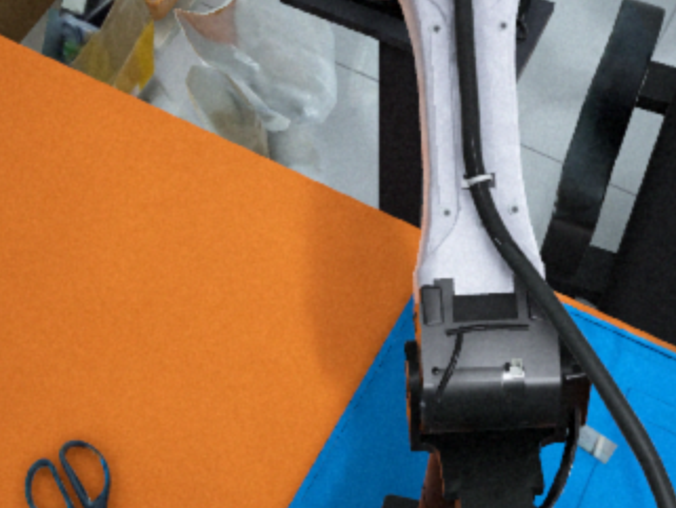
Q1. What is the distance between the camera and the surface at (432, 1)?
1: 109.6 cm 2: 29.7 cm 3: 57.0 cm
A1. 3: 57.0 cm

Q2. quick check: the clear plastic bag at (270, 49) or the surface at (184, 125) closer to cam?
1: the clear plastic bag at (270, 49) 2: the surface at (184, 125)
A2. 2: the surface at (184, 125)

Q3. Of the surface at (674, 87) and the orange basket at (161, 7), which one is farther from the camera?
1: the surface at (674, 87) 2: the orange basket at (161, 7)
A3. 2: the orange basket at (161, 7)

